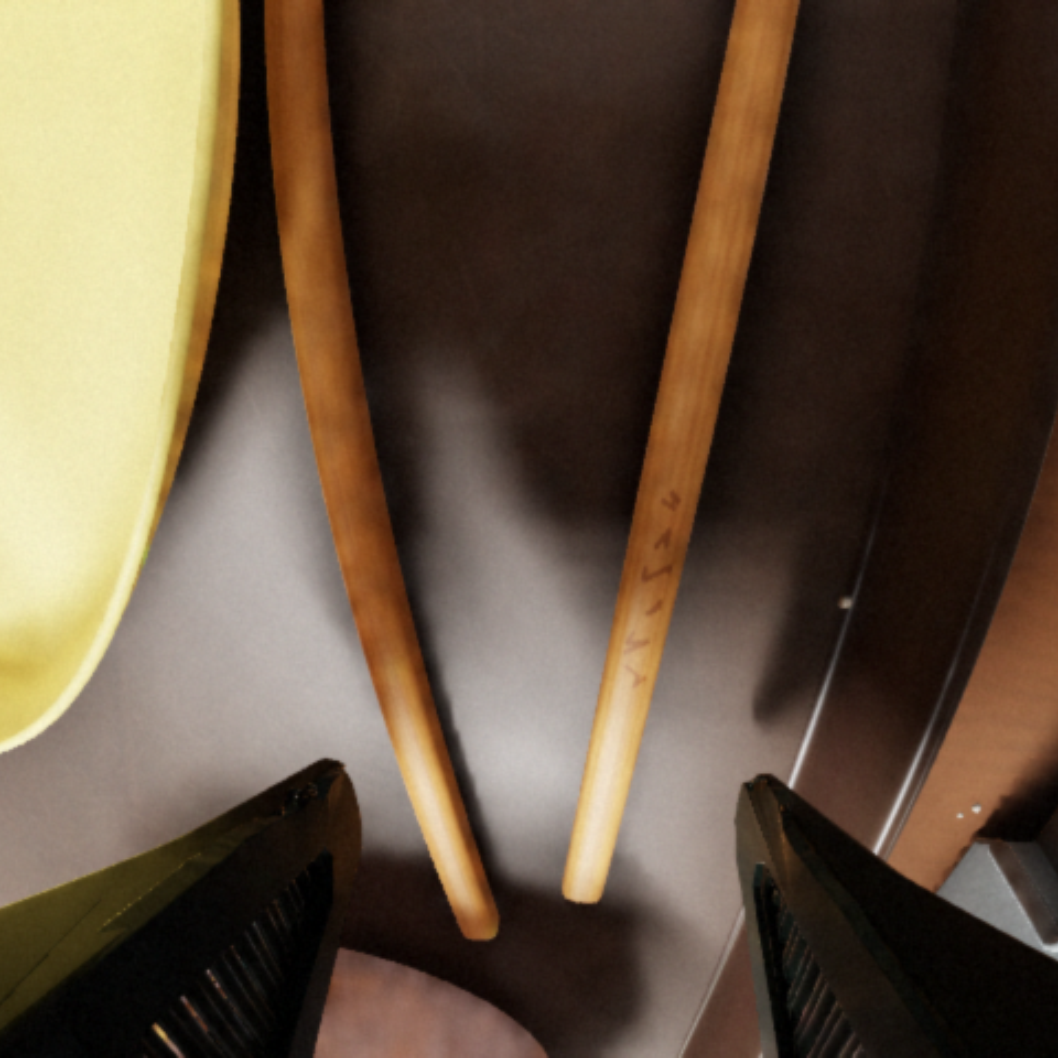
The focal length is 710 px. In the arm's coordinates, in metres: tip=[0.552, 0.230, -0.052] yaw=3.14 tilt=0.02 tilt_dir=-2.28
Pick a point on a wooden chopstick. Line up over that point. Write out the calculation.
Wooden chopstick: pixel (316, 261)
Where the gripper would land: (560, 739)
Gap right in the image ≈ -0.028 m
Gap up in the image ≈ 0.070 m
Image right, in the arm's axes = (cos(yaw), sin(yaw)) = (cos(3.14), sin(3.14)) = (-1.000, 0.002)
Image up, in the arm's axes = (-sin(yaw), cos(yaw)) = (-0.002, -1.000)
Move = gap right × image right + gap up × image up = -0.028 × (-1.000, 0.002) + 0.070 × (-0.002, -1.000) = (0.028, -0.070) m
New position = tip + move = (0.552, 0.230) + (0.028, -0.070) = (0.580, 0.160) m
Length of the move = √(0.028² + (-0.070)²) = 0.075 m
Already lined up (within 0.02 m)? 0.075 ≥ 0.02, so no
